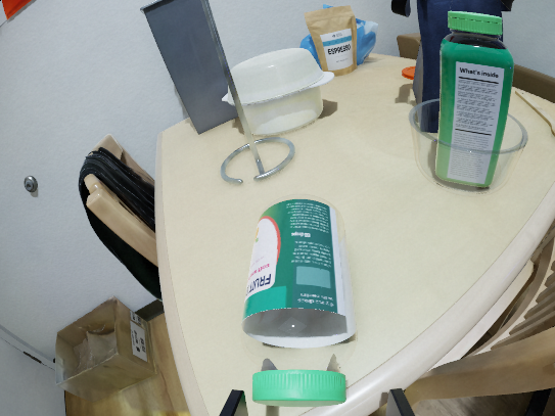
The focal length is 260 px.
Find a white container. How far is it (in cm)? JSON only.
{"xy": [268, 119], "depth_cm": 46.0}
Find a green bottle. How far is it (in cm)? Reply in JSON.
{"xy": [463, 111], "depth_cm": 22.2}
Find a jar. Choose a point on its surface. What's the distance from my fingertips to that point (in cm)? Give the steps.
Where the fingertips would meet: pixel (317, 395), depth ≈ 12.7 cm
Jar: pixel (283, 306), depth ≈ 14.2 cm
Ahead = object depth − fingertip depth = 14.2 − 12.7 = 1.5 cm
Right of the fingertips ≈ -1.9 cm
Down from the fingertips ≈ -5.3 cm
Total distance = √(ahead² + right² + down²) = √(1.5² + (-1.9)² + (-5.3)²) = 5.8 cm
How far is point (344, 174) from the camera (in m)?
0.355
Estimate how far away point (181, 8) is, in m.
0.391
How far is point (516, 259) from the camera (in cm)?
20.8
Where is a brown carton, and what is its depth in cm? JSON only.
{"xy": [110, 352], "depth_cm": 80.8}
